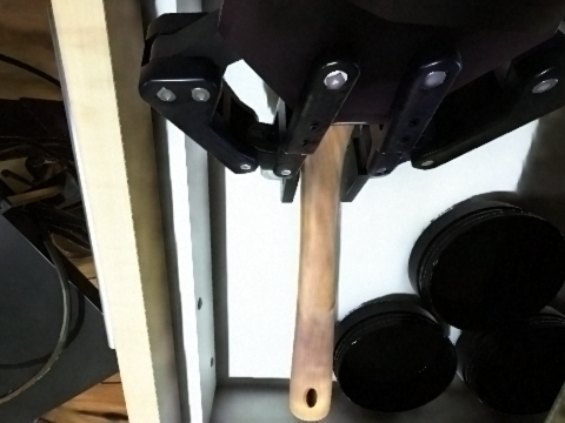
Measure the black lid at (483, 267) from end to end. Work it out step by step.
Physical span ≈ 9.4 cm
Edge pixels: (436, 315), (536, 216)
Apparent span = √((536 - 436)² + (315 - 216)²) = 141 px
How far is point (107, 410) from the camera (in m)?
1.307
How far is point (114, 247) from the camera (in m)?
0.124
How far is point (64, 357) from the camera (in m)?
0.244
